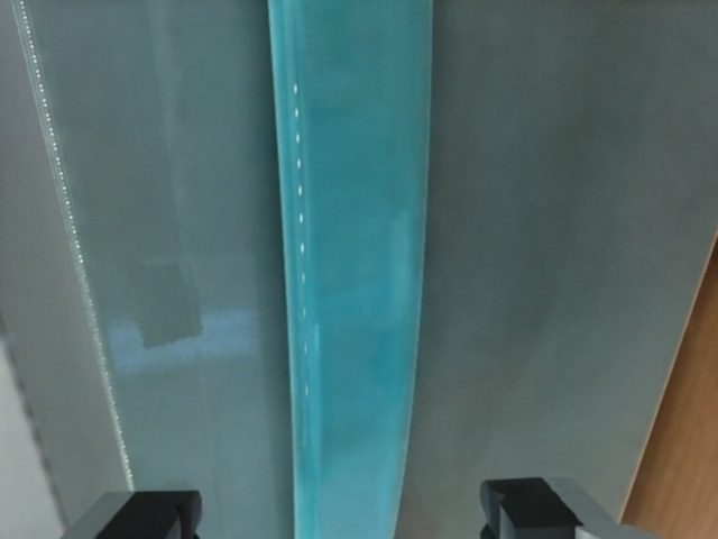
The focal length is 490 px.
Estimate the sideways and vertical offset of the spot at (x=62, y=303) from the gripper's line of sight. Measure in centimeters.
10 centimetres to the left, then 3 centimetres up.
What's the planar correction from the current tool axis to the spot at (x=589, y=92), in centimeters?
6 centimetres to the right, then 8 centimetres up.
teleop check: sideways distance from claw to the spot at (x=695, y=441), in centimeters?
14 centimetres to the right.
Estimate how much forward motion is left before the fingertips draw level with the spot at (x=695, y=441). Measure in centimeters.
10 centimetres.
